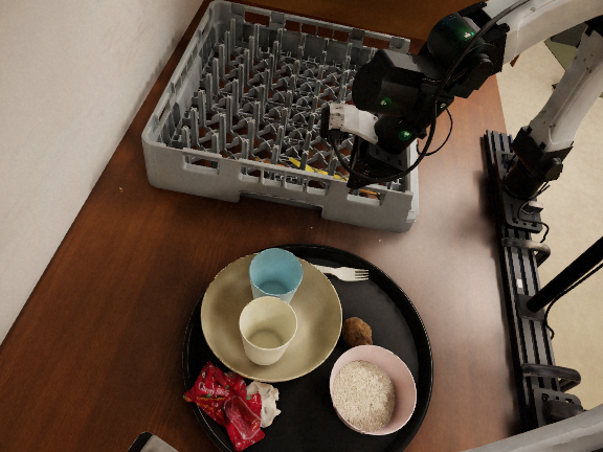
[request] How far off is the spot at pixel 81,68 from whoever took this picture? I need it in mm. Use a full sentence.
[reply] The range from the camera to the spot at pixel 81,68 is 700 millimetres.
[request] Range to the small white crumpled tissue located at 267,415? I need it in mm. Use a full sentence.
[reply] The distance from the camera to the small white crumpled tissue located at 267,415 is 611 millimetres.
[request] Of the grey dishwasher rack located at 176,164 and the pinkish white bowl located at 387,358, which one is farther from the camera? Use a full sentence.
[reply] Of the pinkish white bowl located at 387,358 and the grey dishwasher rack located at 176,164, the camera is farther from the grey dishwasher rack.
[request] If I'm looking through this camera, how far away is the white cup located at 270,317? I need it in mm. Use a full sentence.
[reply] The camera sees the white cup located at 270,317 at a depth of 667 millimetres.
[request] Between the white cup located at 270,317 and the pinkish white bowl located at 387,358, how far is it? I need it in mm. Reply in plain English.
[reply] Straight-line distance, the pinkish white bowl located at 387,358 to the white cup located at 270,317: 177 millimetres.
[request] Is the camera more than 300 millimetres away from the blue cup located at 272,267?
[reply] yep
